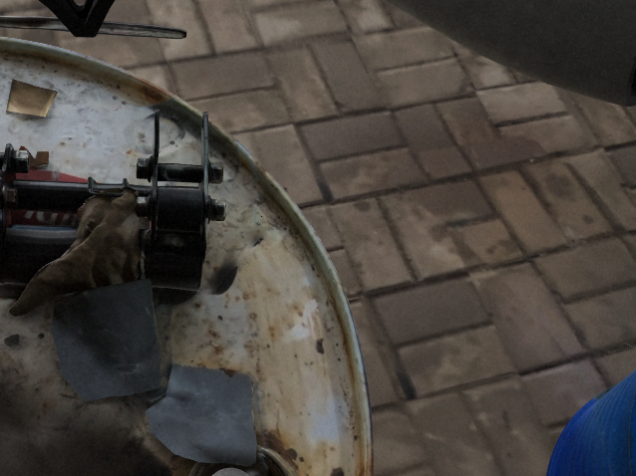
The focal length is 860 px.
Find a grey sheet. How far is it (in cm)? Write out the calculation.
Location: (203, 406)
Edges: (147, 409), (253, 418)
Apparent size = √((253 − 147)² + (418 − 409)²) = 106 px
Actual size ≈ 6.8 cm
Depth = focal length × actual size ÷ apparent size = 860 × 6.8 ÷ 106 = 55.2 cm
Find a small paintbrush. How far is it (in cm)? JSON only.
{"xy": [54, 25], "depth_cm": 56.6}
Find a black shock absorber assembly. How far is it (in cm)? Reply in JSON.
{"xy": [5, 256], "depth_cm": 56.5}
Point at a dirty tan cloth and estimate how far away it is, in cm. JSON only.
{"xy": [92, 265], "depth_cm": 56.3}
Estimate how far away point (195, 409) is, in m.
0.551
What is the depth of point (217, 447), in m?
0.530
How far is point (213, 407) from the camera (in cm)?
55.3
